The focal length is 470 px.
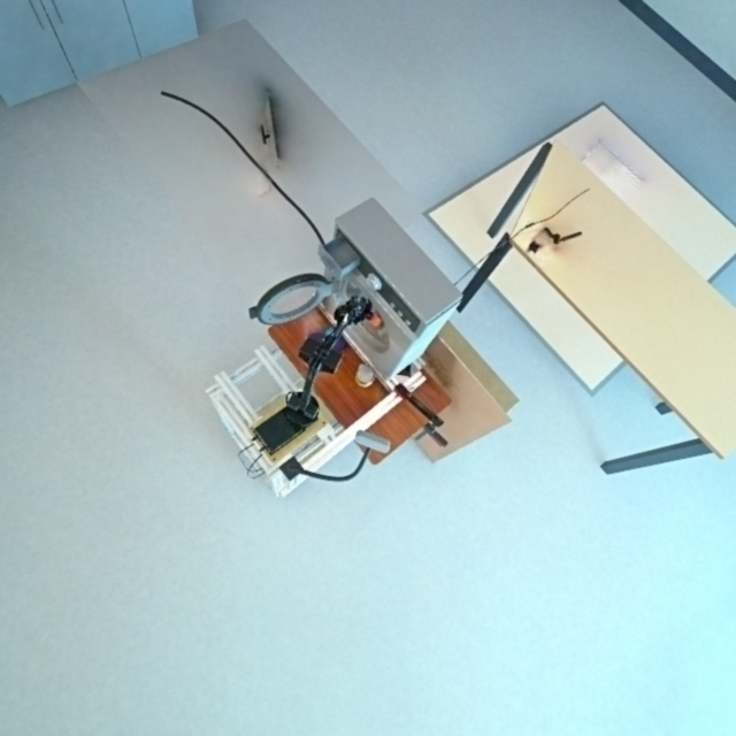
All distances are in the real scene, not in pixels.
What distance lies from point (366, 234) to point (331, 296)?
0.337 metres

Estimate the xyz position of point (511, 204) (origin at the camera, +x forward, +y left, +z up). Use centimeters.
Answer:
(260.5, -79.4, 90.8)

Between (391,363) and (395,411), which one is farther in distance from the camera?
(395,411)

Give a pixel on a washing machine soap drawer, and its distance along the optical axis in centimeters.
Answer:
(329, 254), 131.8 centimeters

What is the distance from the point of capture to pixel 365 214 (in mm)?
1297

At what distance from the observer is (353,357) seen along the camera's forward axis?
5.486 ft

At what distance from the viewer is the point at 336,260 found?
1.315 m

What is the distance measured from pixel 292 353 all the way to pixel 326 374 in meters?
0.138

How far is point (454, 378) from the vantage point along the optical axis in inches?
65.02

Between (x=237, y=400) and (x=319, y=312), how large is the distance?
1.440ft

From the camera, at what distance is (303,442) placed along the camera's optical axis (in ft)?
4.877

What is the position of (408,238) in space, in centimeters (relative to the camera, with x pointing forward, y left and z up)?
(129.3, -11.2, 35.6)

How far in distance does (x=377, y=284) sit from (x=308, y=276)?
8.88 inches

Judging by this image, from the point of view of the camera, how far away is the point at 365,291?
4.422 ft

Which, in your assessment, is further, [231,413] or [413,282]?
[231,413]

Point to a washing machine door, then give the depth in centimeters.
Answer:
(304,296), 146.9 centimeters

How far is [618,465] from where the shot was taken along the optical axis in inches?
92.57

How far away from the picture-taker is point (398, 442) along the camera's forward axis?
62.68 inches

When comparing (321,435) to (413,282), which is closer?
(413,282)
